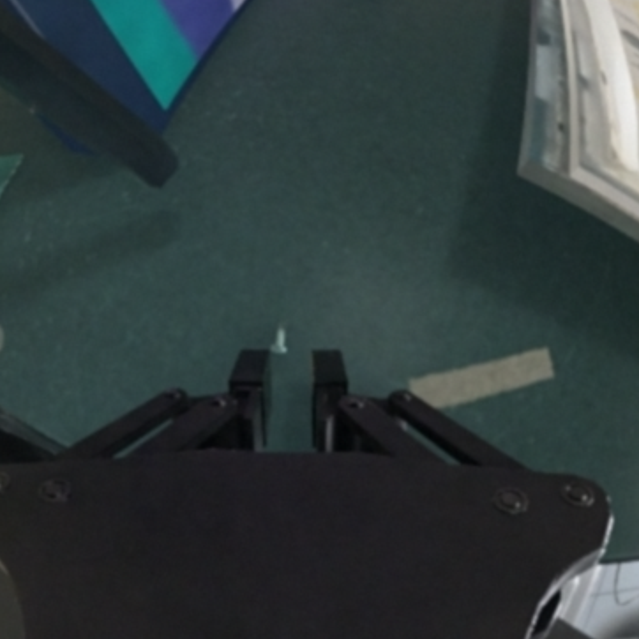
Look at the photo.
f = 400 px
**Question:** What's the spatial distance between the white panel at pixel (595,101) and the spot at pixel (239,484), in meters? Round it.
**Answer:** I'd say 0.14 m.

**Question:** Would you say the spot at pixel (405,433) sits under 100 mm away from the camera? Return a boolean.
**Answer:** True

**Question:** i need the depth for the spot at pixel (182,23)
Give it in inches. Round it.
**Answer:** Roughly 5 in from the viewpoint.

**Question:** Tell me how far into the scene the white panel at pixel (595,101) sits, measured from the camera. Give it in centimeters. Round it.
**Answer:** Roughly 10 cm from the viewpoint.

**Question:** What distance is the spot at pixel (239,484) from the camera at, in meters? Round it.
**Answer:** Roughly 0.05 m from the viewpoint.

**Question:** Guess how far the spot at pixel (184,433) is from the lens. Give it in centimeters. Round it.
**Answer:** Close to 7 cm.

